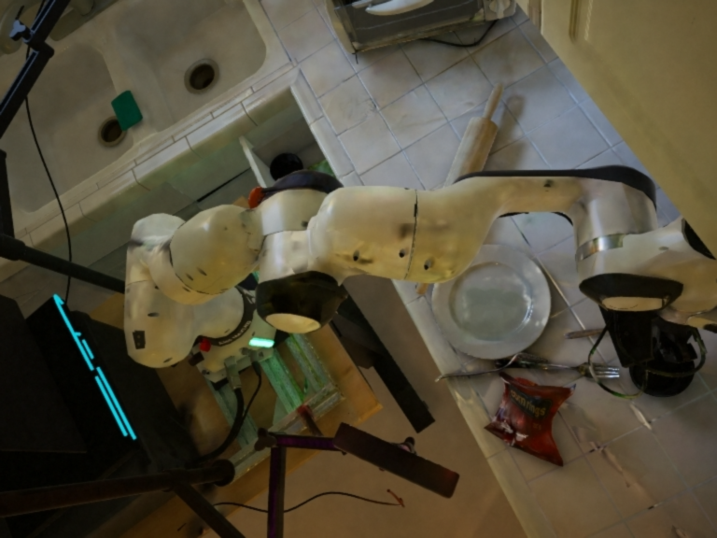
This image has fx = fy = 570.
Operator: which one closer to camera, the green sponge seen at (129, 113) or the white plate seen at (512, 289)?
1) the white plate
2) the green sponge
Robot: 1
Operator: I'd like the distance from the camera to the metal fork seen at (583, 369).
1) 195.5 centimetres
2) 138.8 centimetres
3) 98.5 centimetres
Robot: 3
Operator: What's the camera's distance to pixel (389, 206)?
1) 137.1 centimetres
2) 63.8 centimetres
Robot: 2
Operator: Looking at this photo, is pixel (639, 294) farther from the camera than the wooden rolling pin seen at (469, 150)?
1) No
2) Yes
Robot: 1
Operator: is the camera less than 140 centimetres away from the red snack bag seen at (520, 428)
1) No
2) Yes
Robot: 2
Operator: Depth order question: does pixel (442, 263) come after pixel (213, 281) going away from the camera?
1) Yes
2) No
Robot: 2
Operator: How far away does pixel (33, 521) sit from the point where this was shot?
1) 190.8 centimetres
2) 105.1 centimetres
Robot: 2
